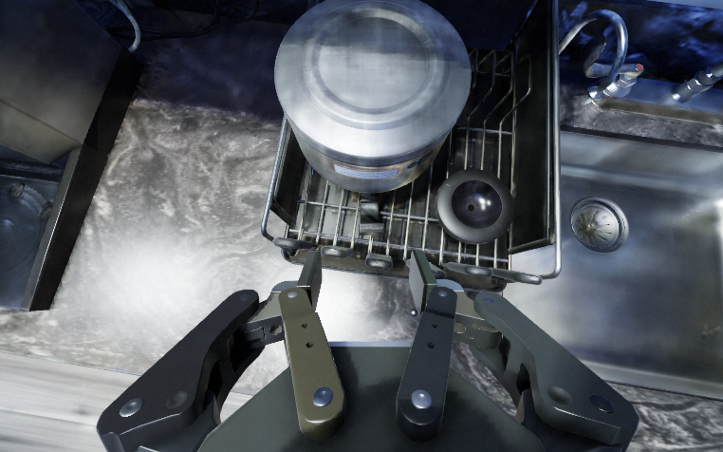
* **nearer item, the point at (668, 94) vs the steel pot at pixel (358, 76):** steel pot at pixel (358, 76)
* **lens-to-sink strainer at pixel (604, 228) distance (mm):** 609
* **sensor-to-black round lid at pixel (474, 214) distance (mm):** 345
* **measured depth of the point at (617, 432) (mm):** 70
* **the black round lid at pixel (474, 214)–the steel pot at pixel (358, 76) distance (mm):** 211
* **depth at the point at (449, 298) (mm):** 119
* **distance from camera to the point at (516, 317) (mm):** 107
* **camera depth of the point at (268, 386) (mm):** 83
